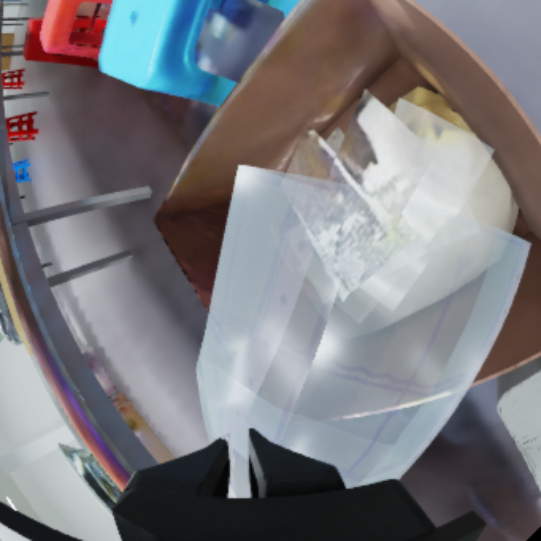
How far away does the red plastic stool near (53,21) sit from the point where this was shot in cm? 45.4 cm
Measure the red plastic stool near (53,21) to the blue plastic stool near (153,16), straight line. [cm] 62.3 cm
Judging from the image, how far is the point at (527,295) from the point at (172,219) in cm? 67.5 cm
